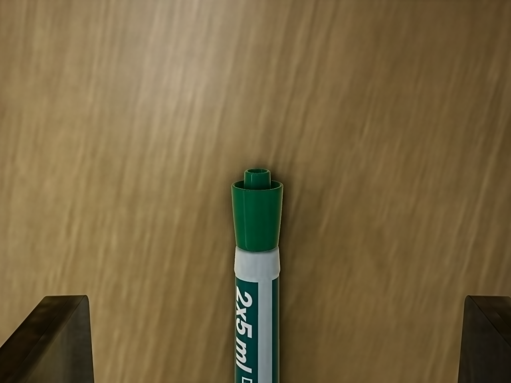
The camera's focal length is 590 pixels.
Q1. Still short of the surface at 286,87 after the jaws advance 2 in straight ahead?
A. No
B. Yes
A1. B

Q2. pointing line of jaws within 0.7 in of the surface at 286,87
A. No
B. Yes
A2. A

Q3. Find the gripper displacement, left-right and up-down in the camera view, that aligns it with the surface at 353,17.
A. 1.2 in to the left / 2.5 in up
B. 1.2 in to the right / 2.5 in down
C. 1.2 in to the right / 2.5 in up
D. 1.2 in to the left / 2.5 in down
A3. C

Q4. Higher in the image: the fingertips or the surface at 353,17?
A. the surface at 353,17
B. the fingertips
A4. A

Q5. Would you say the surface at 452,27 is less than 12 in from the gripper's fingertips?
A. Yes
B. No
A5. A

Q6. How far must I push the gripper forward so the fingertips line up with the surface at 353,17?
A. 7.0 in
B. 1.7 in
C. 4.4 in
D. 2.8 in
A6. C

